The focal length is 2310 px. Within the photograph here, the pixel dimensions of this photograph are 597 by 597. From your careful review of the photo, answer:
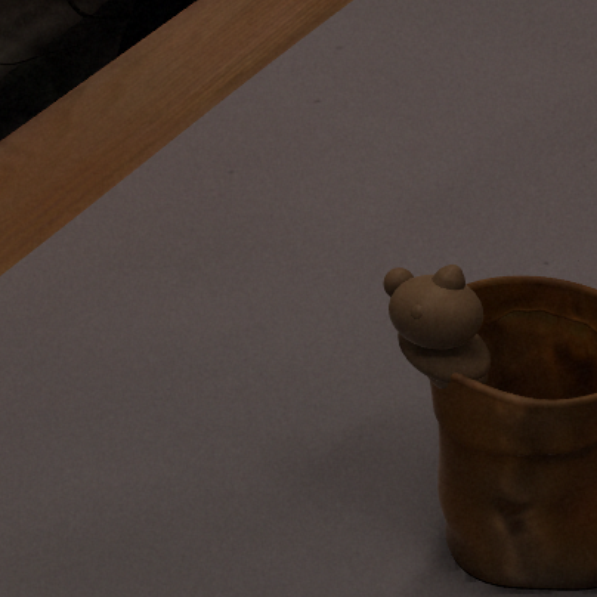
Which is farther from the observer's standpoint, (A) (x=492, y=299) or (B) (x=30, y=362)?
(B) (x=30, y=362)

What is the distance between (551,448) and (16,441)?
21.9 cm

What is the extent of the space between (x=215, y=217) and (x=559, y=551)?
276 mm

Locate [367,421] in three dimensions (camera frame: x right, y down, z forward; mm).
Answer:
(24, 44, 818)

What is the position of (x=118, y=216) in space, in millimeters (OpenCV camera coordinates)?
(-74, -34, 955)

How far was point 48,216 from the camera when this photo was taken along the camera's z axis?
100.4 cm

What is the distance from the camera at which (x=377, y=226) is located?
928mm

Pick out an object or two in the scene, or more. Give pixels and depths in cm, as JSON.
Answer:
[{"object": "brown container", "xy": [540, 469], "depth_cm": 70.8}]

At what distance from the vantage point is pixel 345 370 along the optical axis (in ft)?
2.775

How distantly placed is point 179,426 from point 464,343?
151 mm

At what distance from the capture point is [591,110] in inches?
39.07

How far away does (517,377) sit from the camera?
30.39 inches

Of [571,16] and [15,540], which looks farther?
[571,16]

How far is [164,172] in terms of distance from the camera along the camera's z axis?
3.222 feet

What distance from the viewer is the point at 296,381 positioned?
0.842 metres

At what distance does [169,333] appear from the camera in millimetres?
878

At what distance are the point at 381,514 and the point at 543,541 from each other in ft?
0.232

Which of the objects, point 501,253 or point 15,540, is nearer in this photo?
point 15,540
